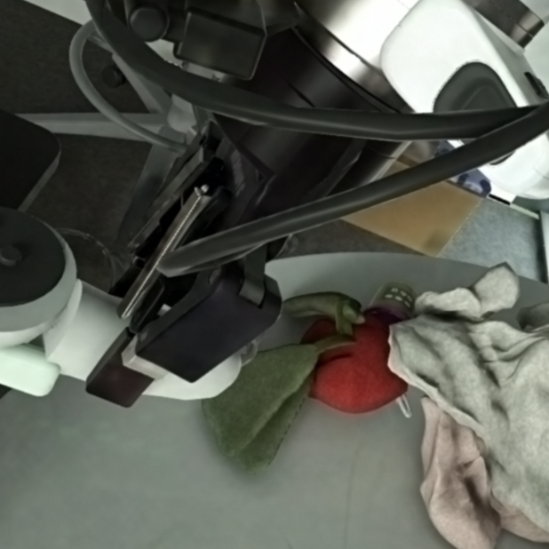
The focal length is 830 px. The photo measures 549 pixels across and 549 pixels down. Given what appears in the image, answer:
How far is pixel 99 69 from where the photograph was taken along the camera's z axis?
81.87 inches

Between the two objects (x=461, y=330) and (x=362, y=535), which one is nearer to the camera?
(x=362, y=535)

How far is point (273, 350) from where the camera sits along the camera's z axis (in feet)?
1.940

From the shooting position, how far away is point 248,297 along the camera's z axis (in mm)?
292

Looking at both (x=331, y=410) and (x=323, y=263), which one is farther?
(x=323, y=263)

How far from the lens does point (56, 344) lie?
13.93 inches

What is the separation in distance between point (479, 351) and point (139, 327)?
1.148ft

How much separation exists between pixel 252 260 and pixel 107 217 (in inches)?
58.67

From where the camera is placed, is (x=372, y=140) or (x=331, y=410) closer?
(x=372, y=140)

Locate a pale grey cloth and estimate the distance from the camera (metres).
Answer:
(505, 398), 0.609 metres

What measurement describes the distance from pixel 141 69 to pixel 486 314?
516 mm

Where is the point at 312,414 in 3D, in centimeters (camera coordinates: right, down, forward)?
(2.8, 10.4, 62.8)

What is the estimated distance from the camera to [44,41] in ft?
6.818

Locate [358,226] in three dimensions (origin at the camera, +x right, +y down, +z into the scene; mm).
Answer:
(205, -118, 2027)

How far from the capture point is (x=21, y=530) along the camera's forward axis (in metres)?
0.499

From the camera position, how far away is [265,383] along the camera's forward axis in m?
0.583

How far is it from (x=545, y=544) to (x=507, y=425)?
97 millimetres

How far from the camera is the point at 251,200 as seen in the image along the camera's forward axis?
12.04 inches
